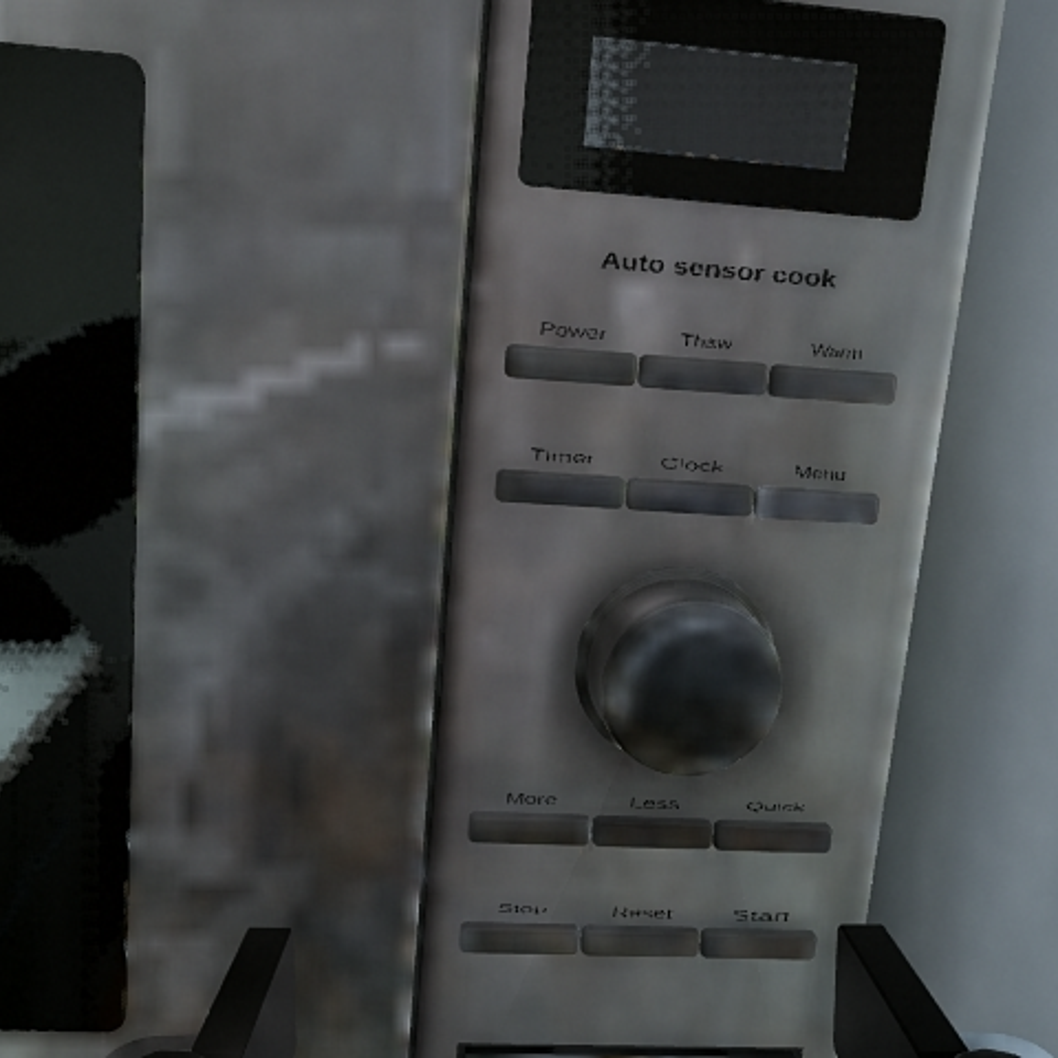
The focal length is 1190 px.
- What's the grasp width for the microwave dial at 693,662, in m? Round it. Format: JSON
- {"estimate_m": 0.04}
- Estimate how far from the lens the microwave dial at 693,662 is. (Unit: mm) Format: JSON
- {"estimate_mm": 197}
